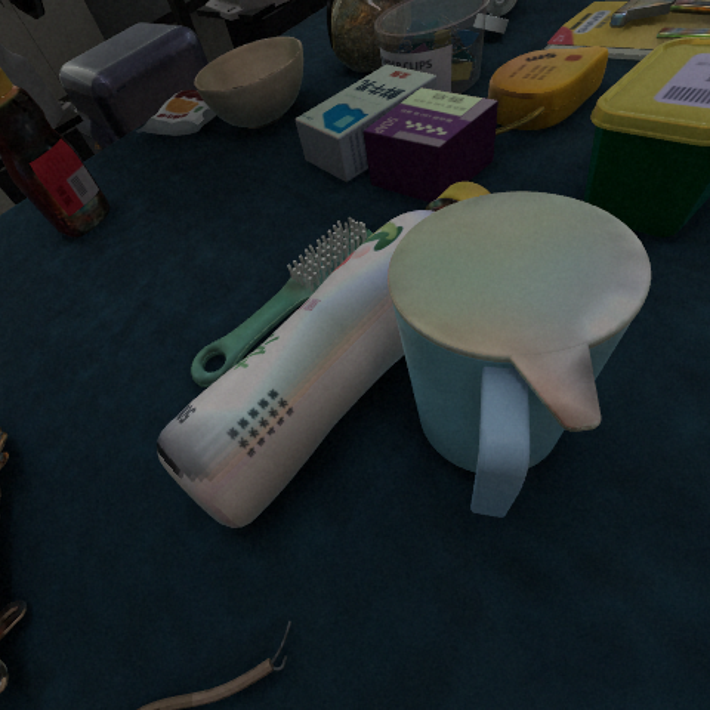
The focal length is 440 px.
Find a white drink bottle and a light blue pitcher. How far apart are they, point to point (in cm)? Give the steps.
White drink bottle: at (343, 327), depth ≈ 20.6 cm
Light blue pitcher: at (463, 389), depth ≈ 14.6 cm
Difference in the image plane ≈ 4.1 cm
Depth difference = 20.6 - 14.6 = 6.0 cm
Distance = √(difference in the image plane² + depth difference²) = √(4.1² + 6.0²) = 7.3 cm
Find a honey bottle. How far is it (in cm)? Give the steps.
Location: (25, 156)
Opposite edges: (14, 182), (66, 141)
Apparent size = √((66 - 14)² + (182 - 141)²) = 66 px
Real size ≈ 5.9 cm
Depth = focal length × real size / apparent size = 440 × 5.9 / 66 = 39.3 cm
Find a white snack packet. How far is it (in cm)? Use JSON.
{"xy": [169, 120], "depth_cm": 51.3}
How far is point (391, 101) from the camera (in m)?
0.357
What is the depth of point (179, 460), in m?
0.181
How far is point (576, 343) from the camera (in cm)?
11.9
